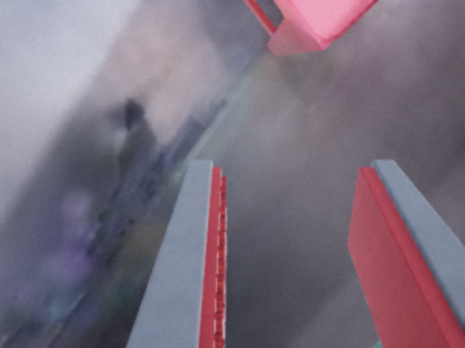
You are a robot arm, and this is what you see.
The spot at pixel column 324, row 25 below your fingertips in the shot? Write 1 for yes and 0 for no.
0.

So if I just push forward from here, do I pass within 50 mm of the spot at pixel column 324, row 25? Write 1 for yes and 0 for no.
0

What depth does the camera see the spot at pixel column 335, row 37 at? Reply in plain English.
Roughly 502 mm.

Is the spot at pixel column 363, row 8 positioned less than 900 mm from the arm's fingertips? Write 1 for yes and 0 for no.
1

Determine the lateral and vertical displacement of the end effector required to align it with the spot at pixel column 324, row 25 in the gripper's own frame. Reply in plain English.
It's 83 mm right and 48 mm down.

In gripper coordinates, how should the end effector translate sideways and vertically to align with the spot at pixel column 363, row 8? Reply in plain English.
It's 122 mm right and 31 mm down in the gripper's frame.

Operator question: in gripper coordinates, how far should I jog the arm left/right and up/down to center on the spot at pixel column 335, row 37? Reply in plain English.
Move 96 mm right and 61 mm down.

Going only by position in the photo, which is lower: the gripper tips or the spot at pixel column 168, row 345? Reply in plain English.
The spot at pixel column 168, row 345 is lower in the photo.

